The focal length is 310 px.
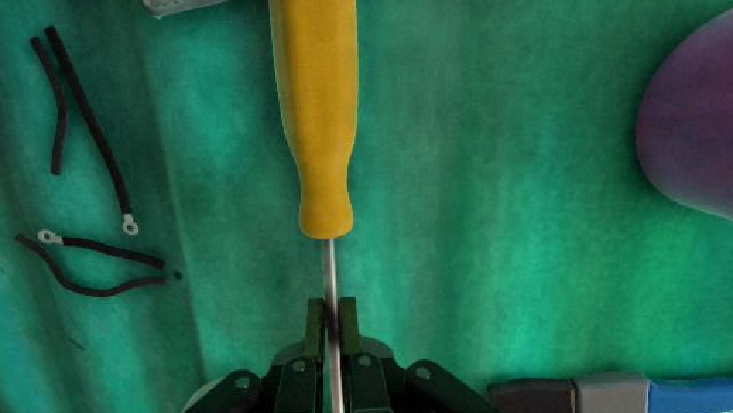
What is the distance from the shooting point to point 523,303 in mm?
186

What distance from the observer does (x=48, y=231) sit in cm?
16.9

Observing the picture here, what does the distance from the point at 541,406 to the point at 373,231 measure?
14.6 centimetres

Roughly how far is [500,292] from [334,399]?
0.110 meters

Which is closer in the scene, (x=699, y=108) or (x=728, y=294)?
(x=699, y=108)

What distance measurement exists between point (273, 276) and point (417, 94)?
5.17 inches

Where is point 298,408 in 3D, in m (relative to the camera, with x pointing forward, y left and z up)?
(0.089, 0.021, -0.061)

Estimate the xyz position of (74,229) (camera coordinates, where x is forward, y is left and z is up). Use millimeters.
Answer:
(179, 188, -15)

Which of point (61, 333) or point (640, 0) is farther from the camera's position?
point (61, 333)

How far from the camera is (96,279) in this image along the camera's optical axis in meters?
0.188

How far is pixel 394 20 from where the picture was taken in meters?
0.154

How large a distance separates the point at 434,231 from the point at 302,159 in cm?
9.3

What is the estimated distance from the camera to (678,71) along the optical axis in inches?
5.65

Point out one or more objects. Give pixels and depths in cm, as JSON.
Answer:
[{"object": "curved black strip", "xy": [57, 273], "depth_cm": 17.8}, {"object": "yellow handled screwdriver", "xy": [326, 74], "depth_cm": 10.4}, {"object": "blue brush", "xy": [626, 408], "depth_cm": 18.9}, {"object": "short black strip", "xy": [50, 72], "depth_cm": 15.2}, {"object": "short black wire", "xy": [93, 246], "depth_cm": 17.3}]

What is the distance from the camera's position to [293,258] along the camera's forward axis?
0.184 metres

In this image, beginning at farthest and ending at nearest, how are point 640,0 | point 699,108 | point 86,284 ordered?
point 86,284
point 640,0
point 699,108

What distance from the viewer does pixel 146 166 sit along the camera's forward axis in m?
0.173

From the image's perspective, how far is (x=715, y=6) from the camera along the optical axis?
0.156 meters
